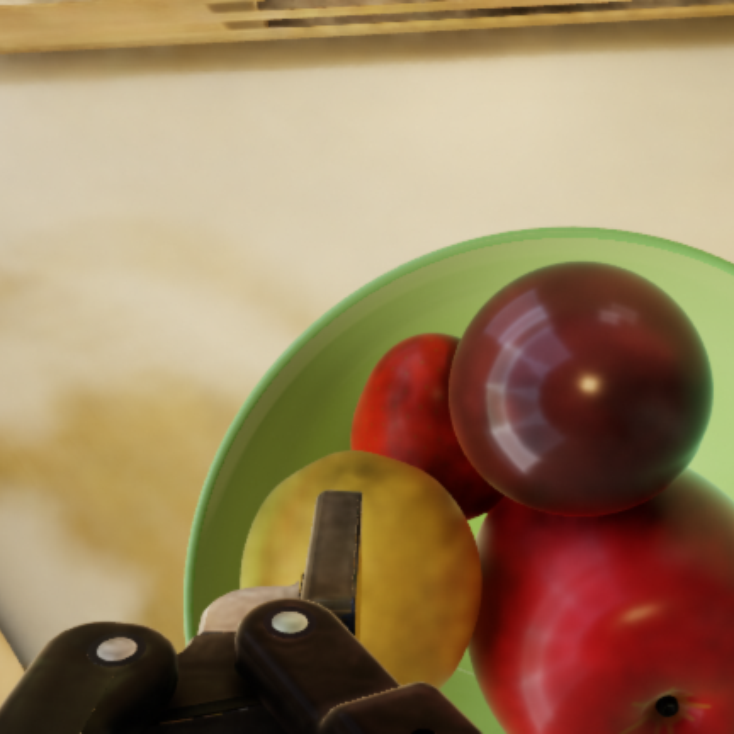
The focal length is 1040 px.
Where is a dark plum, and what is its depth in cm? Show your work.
Location: (561, 418)
Opposite edges: (448, 389), (713, 389)
Size in pixels = 713 - 448 = 265 px
Actual size ~ 5.3 cm
Distance from the camera = focal length * actual size / size in pixels = 1040 * 5.3 / 265 = 20.8 cm
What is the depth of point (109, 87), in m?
0.276
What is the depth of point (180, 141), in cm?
27.8
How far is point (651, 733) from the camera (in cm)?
22.4
